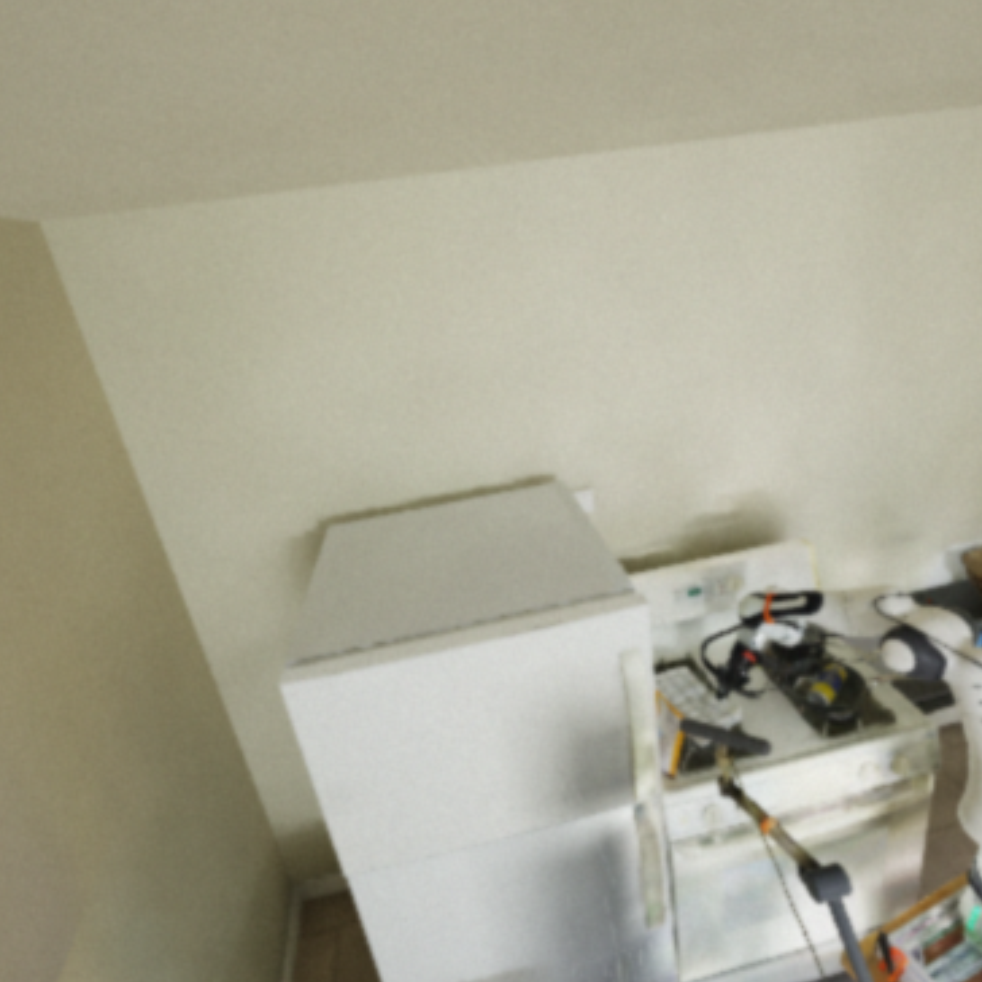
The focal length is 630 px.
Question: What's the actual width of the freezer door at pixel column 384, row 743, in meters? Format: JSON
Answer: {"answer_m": 0.70}

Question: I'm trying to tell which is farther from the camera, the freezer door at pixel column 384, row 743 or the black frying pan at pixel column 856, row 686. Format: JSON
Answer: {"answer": "black frying pan"}

